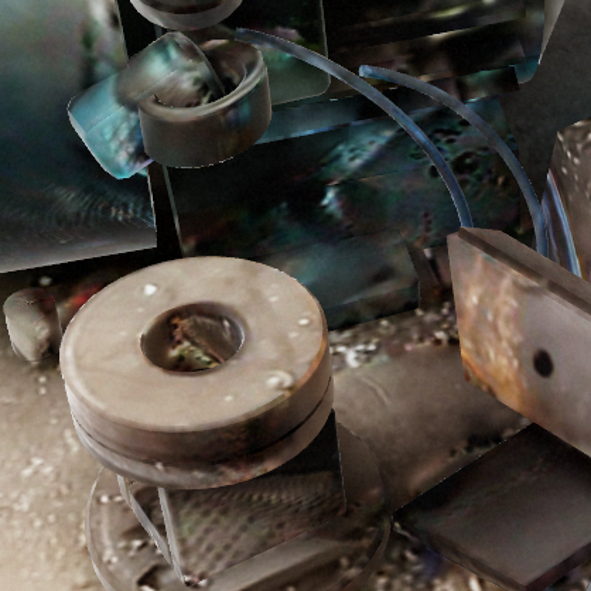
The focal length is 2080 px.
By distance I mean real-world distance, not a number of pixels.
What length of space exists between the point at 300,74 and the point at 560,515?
7.34 inches

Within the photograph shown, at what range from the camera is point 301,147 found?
0.858 metres

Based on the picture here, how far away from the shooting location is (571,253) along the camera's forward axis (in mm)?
818

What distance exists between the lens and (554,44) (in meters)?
0.968

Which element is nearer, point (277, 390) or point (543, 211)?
point (277, 390)

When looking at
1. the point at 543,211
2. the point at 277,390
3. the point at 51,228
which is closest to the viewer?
the point at 277,390

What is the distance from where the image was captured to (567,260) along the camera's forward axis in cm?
82.4

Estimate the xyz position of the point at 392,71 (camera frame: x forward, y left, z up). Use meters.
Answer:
(0.767, -0.035, 0.082)

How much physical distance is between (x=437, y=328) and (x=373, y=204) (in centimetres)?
5.8

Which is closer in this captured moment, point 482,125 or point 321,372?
point 321,372

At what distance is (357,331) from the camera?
837 millimetres

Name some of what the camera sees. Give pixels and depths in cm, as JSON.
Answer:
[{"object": "rusty steel angle plate", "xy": [508, 313], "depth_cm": 73.9}]

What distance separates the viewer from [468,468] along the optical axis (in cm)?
76.3

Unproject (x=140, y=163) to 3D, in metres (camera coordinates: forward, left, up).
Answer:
(0.738, 0.055, 0.047)

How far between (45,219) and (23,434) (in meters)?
0.092

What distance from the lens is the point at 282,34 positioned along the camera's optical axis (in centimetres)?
75.6

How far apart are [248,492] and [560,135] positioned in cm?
18.9

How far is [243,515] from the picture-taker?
72.1 cm
